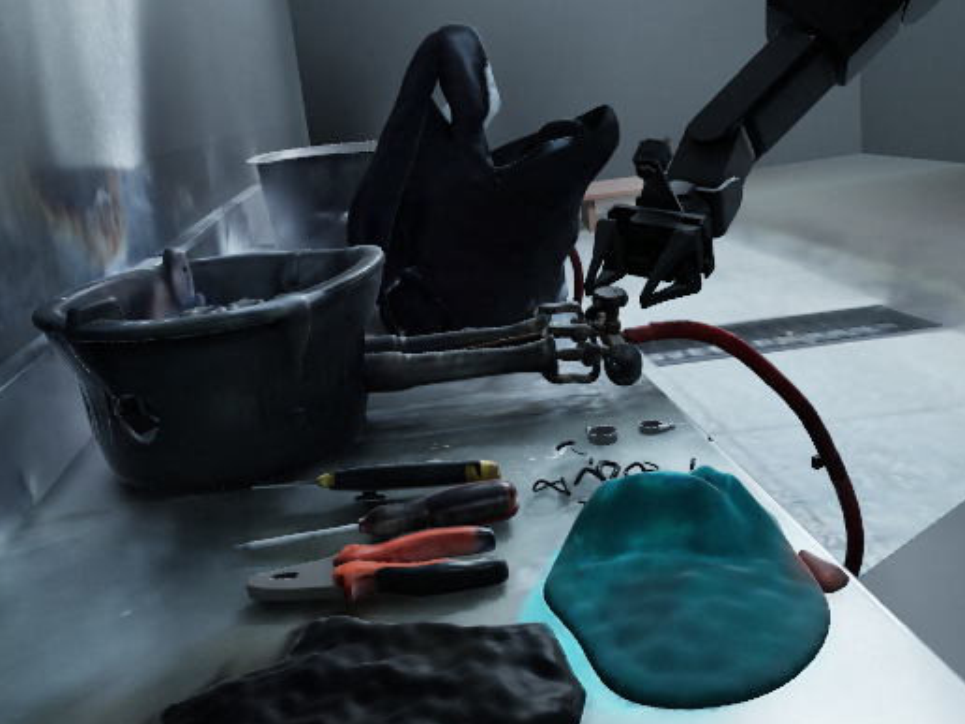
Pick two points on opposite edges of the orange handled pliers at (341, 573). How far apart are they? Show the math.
Real span: about 13.6 cm
Edges: (246, 585), (456, 559)
Span in pixels = sqrt((456 - 246)^2 + (585 - 559)^2) = 212 px
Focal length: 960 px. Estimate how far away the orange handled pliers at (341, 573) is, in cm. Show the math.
Depth = focal length * real span / span in pixels = 960 * 13.6 / 212 = 61.6 cm
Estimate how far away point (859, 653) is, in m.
0.487
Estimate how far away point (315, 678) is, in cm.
51.3
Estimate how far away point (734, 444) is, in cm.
190.4
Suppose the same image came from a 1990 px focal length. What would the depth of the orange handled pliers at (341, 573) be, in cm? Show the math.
Depth = focal length * real span / span in pixels = 1990 * 13.6 / 212 = 127.7 cm
